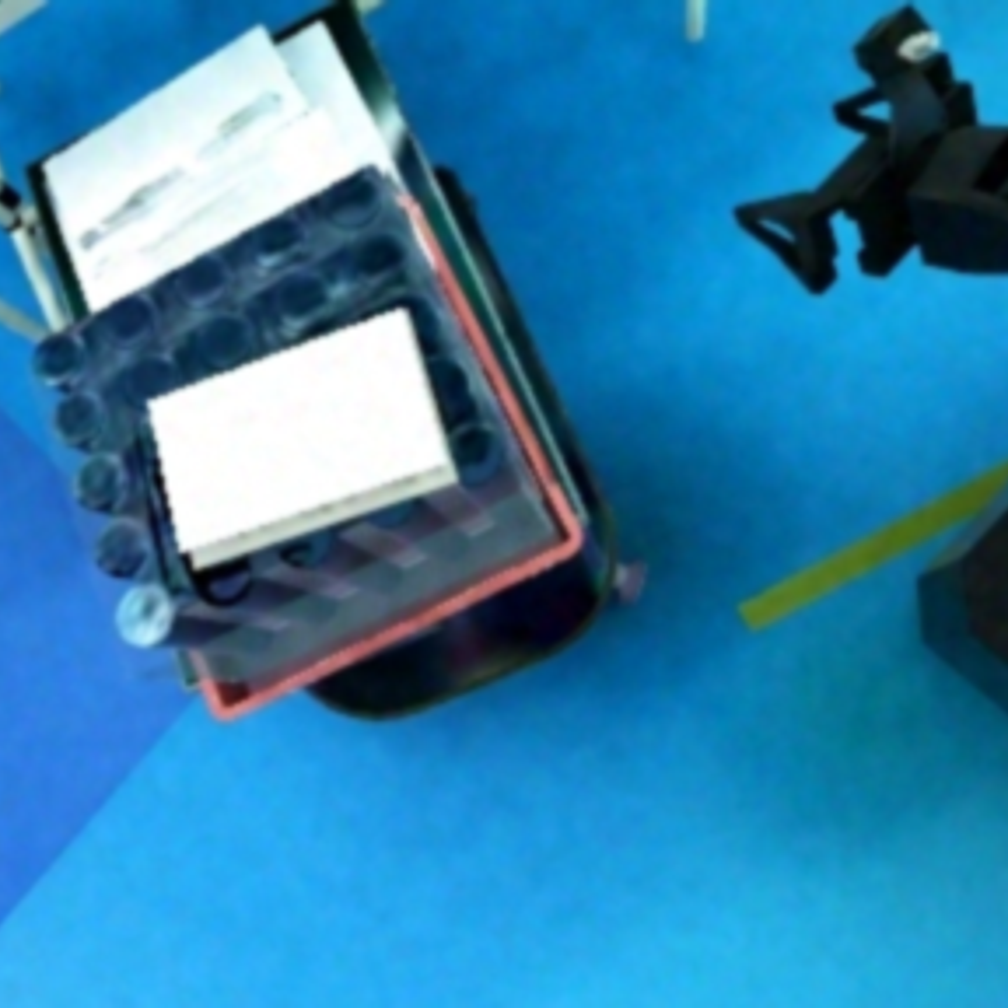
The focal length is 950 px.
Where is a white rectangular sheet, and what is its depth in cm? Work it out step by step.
Pixel: (208, 120)
Edges: (56, 213), (363, 99)
Size in pixels = √((363 − 56)² + (213 − 99)²) = 327 px
Real size ≈ 35.6 cm
Depth = focal length × real size ÷ size in pixels = 950 × 35.6 ÷ 327 = 103.4 cm
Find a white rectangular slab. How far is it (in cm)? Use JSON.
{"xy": [365, 505], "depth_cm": 73.2}
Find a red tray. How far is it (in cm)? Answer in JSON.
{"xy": [236, 694], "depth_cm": 93.5}
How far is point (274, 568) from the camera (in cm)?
76.1
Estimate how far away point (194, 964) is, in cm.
142.5
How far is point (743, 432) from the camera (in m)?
1.396
